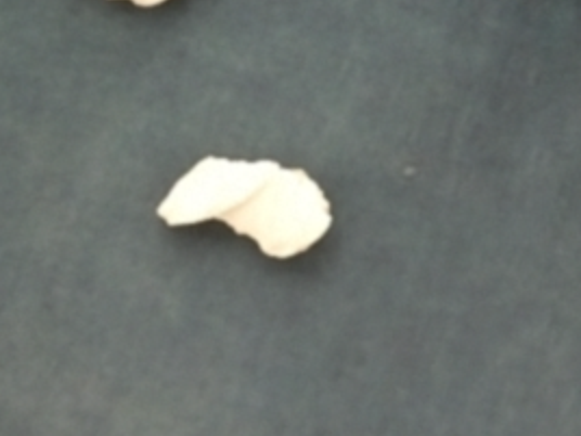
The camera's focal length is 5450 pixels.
* **point column 293, row 356 z distance from camera:** 6.0 feet.
* **range to point column 497, row 174:** 6.1 feet.
* **depth of point column 228, row 372:** 6.0 feet.
* **depth at point column 445, row 33:** 6.2 feet.
* **Euclidean point column 293, row 356–point column 566, row 389:** 0.3 feet.
